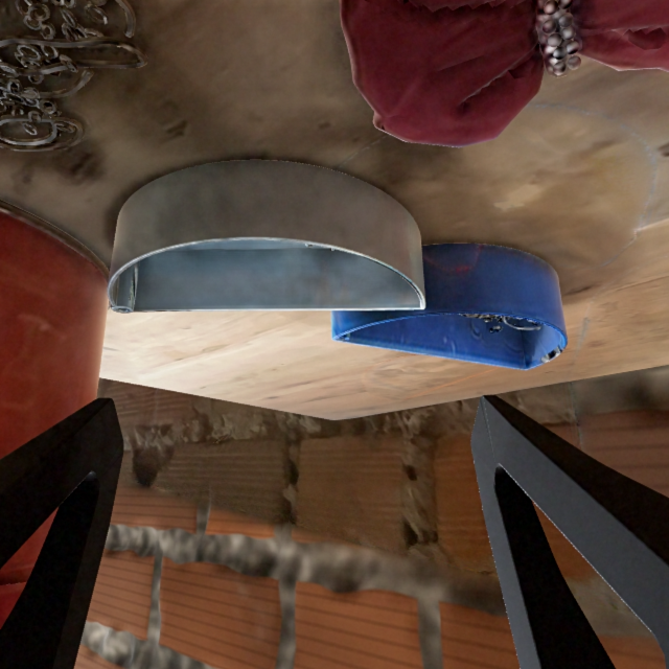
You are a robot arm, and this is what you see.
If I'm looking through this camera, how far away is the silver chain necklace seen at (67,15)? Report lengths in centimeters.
Roughly 9.8cm.
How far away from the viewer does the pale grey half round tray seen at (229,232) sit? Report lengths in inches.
The depth is 5.2in.
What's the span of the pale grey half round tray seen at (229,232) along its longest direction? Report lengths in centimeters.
Around 8.6cm long.
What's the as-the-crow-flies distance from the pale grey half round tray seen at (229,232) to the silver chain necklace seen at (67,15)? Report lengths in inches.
Roughly 2.1in.
